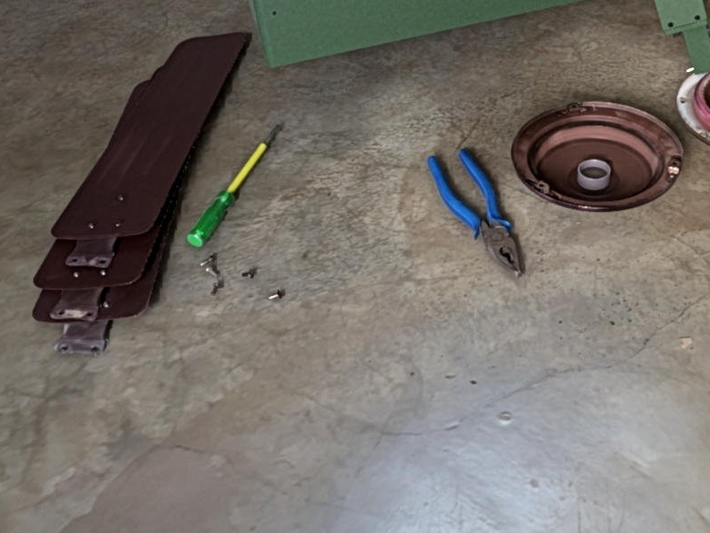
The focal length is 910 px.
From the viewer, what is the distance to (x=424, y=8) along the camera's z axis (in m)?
1.165

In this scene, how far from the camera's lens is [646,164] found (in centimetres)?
105.2

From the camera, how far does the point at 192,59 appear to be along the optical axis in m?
1.330

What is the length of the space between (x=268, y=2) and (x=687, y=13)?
19.67 inches

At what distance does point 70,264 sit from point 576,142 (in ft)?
1.997

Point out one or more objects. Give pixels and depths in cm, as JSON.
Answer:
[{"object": "fan blade", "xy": [108, 201], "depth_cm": 109.1}, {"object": "blue handled pliers", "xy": [506, 249], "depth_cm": 98.2}, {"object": "green handled screwdriver", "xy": [225, 196], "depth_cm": 108.5}]

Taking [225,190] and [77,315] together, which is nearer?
[77,315]

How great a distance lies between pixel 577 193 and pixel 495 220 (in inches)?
4.34

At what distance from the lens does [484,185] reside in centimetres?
104.8

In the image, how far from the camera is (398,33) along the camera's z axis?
1183 millimetres

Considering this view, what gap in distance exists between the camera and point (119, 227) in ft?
3.424

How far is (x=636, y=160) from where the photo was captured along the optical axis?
106.1cm

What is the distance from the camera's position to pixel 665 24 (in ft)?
2.906

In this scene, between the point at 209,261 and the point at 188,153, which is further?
the point at 188,153

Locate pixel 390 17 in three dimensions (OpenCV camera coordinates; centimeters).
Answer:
(4.5, -32.1, 116.4)

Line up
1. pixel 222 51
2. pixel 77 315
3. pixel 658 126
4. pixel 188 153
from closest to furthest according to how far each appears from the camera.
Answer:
pixel 77 315 < pixel 658 126 < pixel 188 153 < pixel 222 51

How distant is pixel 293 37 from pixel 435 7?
0.622ft

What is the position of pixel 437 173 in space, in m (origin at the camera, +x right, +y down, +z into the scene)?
(0.098, -0.110, 1.071)
